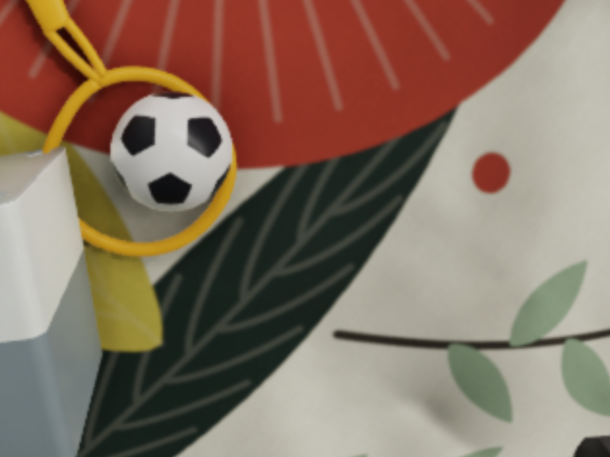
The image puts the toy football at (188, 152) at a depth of 182 mm.
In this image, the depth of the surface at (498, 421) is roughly 261 mm.
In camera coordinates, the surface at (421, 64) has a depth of 216 mm.
